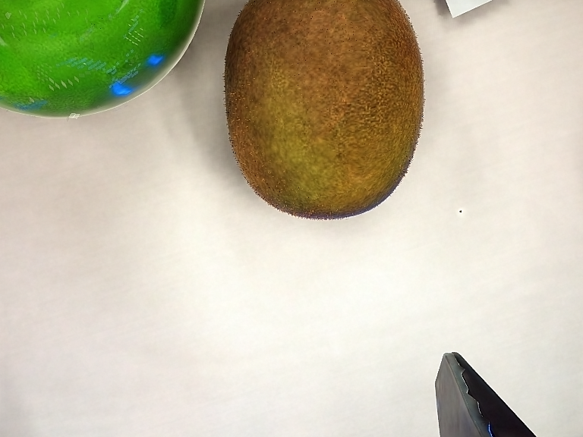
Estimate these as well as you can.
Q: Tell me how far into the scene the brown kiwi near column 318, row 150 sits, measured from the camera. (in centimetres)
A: 16.0 centimetres
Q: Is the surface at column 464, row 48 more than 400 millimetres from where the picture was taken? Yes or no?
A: no
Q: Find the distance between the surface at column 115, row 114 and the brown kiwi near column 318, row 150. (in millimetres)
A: 83 millimetres
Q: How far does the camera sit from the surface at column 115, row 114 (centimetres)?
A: 20.7 centimetres
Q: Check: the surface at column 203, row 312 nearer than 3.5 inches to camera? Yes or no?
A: no
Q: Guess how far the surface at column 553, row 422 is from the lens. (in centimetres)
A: 23.4 centimetres
